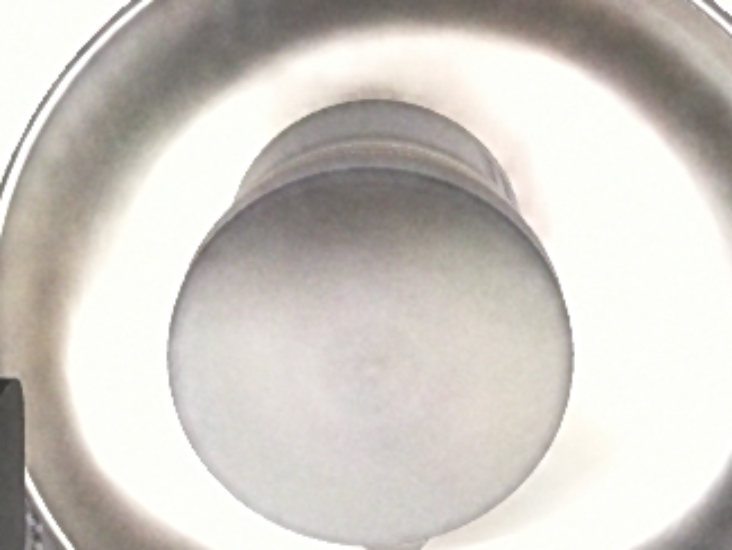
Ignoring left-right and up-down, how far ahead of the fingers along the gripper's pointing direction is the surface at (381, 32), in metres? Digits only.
0.087
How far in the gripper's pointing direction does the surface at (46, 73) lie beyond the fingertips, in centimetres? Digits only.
9.0
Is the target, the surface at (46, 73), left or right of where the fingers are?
left
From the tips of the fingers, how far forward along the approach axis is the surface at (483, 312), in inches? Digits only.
1.5
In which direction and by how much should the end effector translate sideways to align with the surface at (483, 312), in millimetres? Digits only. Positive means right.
+11
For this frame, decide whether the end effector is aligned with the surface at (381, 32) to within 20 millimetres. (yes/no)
no
